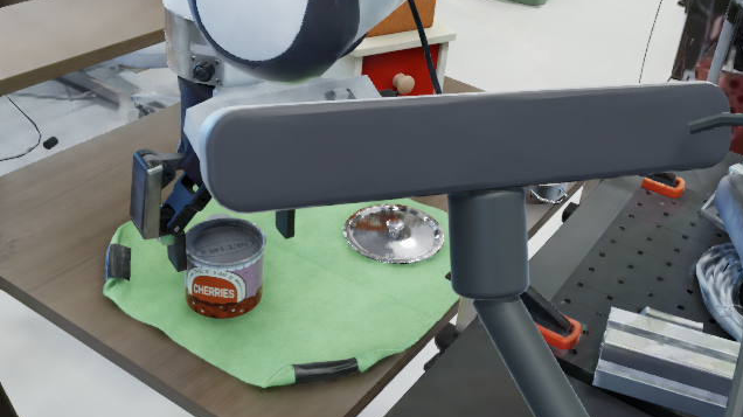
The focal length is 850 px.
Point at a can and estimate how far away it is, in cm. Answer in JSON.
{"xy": [240, 296], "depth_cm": 68.7}
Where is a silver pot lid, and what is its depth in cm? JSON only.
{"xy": [383, 234], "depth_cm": 81.9}
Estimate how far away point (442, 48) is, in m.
1.033
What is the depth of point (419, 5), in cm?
99.8
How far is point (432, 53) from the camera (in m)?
1.033
